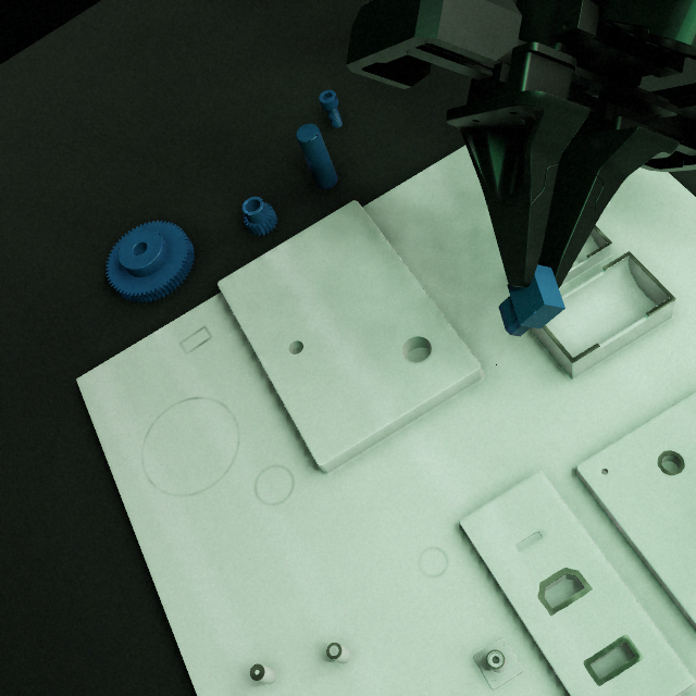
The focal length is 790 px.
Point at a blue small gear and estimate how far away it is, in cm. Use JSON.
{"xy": [261, 221], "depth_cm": 53.6}
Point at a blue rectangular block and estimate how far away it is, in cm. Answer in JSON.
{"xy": [519, 310], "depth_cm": 33.5}
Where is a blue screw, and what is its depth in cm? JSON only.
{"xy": [324, 99], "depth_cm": 55.7}
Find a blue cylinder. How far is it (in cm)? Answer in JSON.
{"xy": [309, 145], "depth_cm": 51.1}
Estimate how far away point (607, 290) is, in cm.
44.8
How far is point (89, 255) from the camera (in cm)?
57.7
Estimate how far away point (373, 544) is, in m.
0.418
